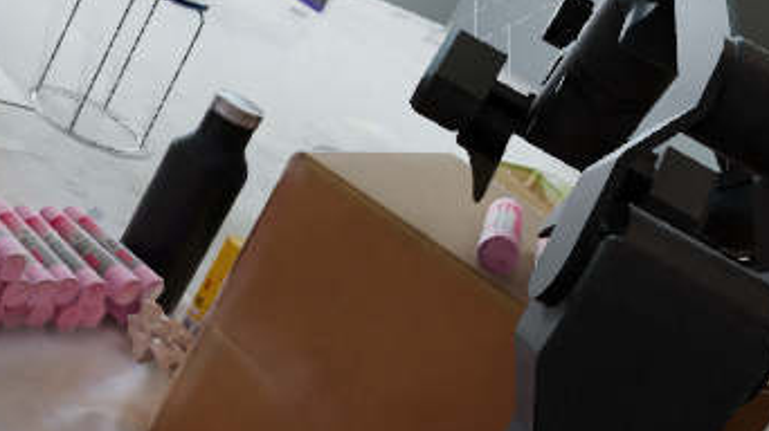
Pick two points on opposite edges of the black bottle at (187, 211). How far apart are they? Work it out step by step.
Actual size ~ 7.6 cm
Edges: (146, 189), (220, 229)
Size in pixels = sqrt((220 - 146)**2 + (229 - 189)**2) = 84 px
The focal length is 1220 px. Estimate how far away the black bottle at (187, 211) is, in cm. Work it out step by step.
Depth = focal length * actual size / size in pixels = 1220 * 7.6 / 84 = 110.4 cm
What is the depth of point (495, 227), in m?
0.801
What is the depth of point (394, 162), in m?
0.929
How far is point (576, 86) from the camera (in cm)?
67.1
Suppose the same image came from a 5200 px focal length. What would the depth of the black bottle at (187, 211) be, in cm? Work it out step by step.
Depth = focal length * actual size / size in pixels = 5200 * 7.6 / 84 = 470.5 cm
